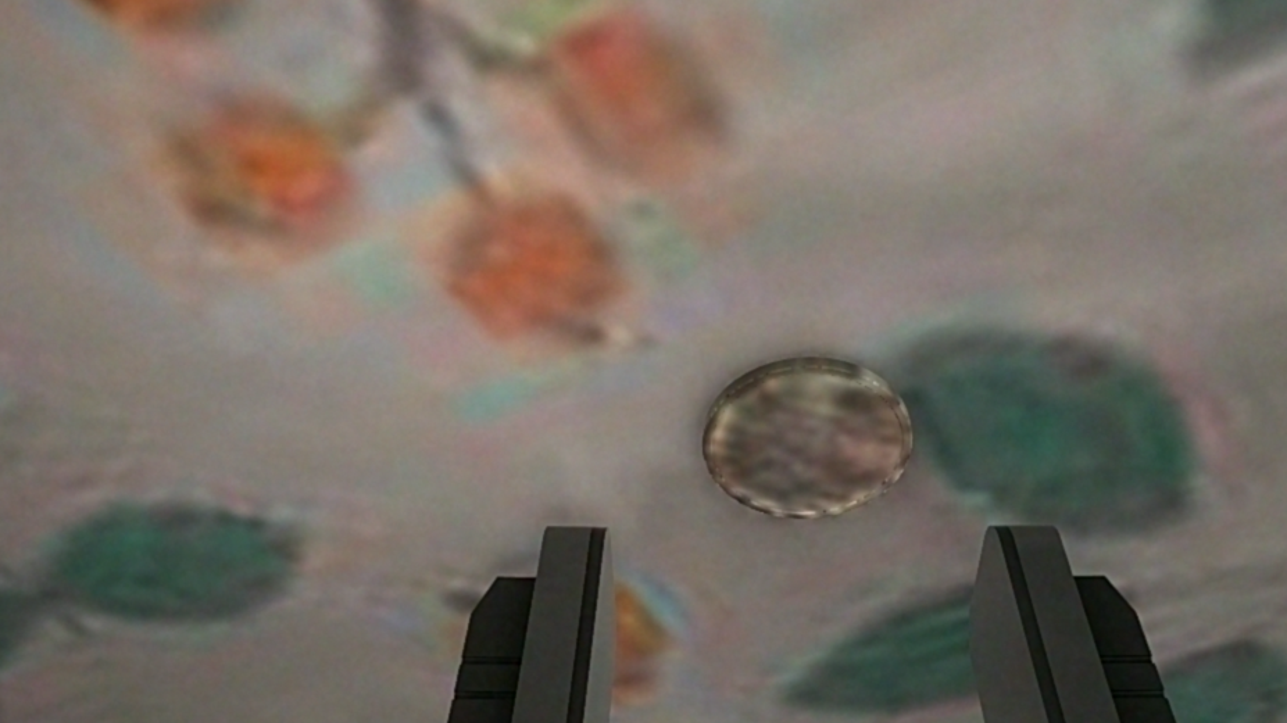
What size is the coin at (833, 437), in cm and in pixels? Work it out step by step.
Actual span: about 2.5 cm
Edge pixels: (702, 437), (912, 437)
Span in pixels = 912 - 702 = 210 px
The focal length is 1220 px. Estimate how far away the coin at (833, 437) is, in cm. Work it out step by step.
Distance from the camera = focal length * actual span / span in pixels = 1220 * 2.5 / 210 = 14.5 cm
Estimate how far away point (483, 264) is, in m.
0.132
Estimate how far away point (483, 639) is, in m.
0.125
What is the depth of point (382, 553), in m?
0.161
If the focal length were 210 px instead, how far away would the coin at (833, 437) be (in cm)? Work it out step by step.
Distance from the camera = focal length * actual span / span in pixels = 210 * 2.5 / 210 = 2.5 cm
